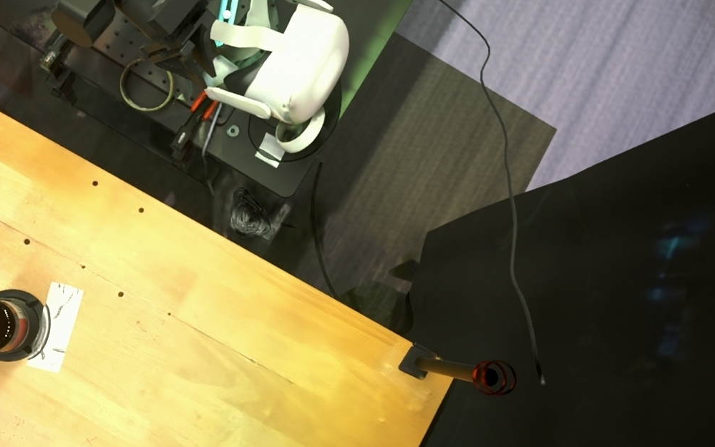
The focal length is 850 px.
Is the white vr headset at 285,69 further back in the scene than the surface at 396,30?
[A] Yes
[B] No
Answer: B
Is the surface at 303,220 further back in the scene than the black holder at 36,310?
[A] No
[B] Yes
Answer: B
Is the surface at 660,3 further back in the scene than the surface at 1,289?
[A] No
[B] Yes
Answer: B
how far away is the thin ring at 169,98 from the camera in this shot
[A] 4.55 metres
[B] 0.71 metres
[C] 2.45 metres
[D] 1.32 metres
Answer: D
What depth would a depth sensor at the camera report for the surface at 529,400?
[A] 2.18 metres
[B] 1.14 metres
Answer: B
